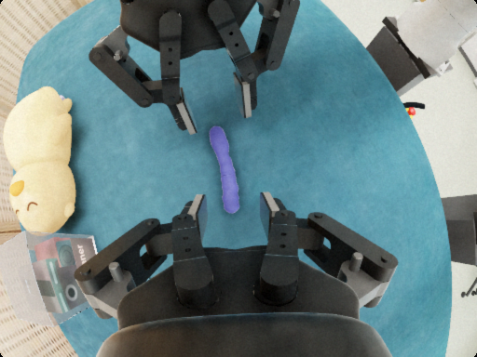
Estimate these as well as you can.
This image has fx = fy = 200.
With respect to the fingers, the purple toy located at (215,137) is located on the left.
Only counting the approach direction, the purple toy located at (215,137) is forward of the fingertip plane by 8.2 cm.
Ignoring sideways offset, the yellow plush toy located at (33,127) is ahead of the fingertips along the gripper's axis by 3.1 cm.
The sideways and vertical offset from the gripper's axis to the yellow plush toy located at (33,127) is 24.3 cm to the left and 8.1 cm up.
